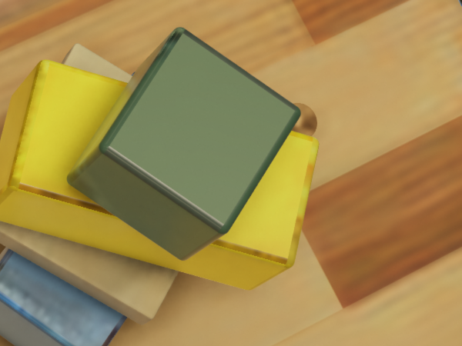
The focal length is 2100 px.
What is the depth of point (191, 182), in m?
0.39
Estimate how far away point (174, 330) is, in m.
0.48
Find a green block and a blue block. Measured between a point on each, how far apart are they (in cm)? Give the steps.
Green block: at (193, 148), depth ≈ 39.0 cm
Blue block: at (64, 315), depth ≈ 44.8 cm
Offset across the image ≈ 4.1 cm
Depth offset = 44.8 - 39.0 = 5.8 cm
Straight-line distance = √(offset across the image² + depth offset²) = √(4.1² + 5.8²) = 7.1 cm
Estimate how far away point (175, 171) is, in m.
0.39
